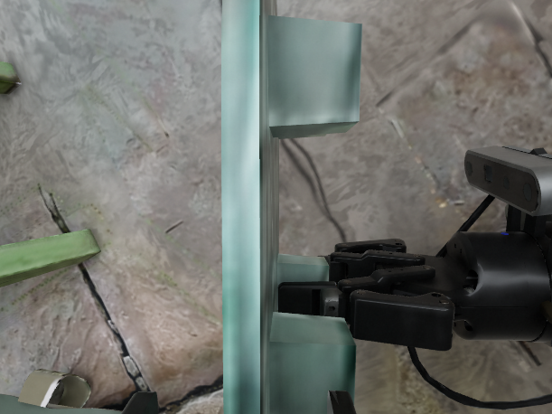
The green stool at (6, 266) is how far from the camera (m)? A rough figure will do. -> about 0.59 m
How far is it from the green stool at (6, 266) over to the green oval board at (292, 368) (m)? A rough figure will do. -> about 0.51 m
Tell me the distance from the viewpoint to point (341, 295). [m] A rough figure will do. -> about 0.31 m
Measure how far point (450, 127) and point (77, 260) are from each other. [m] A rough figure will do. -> about 0.53 m
